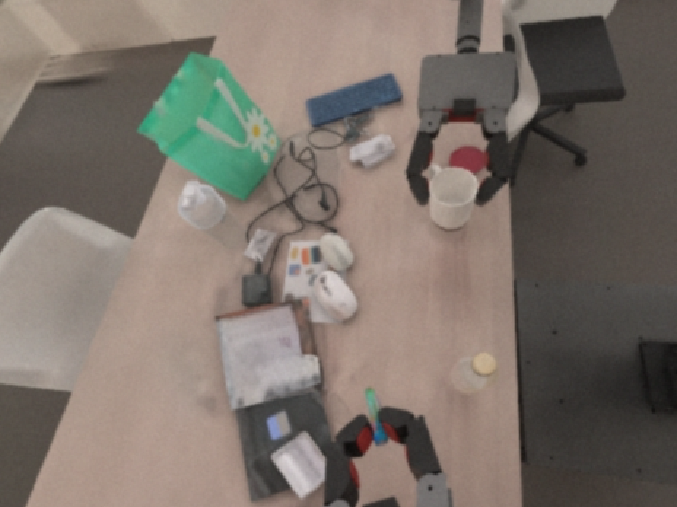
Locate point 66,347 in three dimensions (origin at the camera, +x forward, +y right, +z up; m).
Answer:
(0.945, -0.709, -0.249)

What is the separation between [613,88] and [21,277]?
188.9 cm

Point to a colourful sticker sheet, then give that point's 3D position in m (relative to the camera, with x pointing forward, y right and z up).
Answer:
[298,276], at (0.827, -0.091, -0.055)

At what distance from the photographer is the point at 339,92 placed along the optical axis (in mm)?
1045

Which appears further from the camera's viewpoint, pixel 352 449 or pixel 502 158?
pixel 502 158

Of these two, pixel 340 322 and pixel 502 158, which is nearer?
pixel 502 158

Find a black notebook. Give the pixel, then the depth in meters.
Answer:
(254, 423), 0.697 meters

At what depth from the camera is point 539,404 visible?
88.8cm

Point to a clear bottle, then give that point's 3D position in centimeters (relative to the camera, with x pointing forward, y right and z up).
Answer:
[467,375], at (48.8, 19.1, -17.9)

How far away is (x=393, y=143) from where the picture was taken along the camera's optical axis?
0.914 m

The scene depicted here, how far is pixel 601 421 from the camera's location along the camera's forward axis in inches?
33.07

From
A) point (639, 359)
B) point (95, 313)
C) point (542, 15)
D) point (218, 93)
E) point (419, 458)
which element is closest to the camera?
point (419, 458)

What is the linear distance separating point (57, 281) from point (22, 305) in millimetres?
91

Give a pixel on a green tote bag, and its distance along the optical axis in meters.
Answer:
(203, 124), 0.767 meters

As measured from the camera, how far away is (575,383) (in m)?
0.889

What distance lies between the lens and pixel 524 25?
1416mm

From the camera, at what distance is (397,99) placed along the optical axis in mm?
985

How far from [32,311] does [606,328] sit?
1.512 metres

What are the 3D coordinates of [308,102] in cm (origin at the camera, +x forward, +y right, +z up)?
(105.6, -8.3, 44.9)

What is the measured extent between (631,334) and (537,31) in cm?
122.6

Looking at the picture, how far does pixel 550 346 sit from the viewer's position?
3.088ft

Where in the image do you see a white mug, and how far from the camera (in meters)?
[457, 191], 0.708 meters
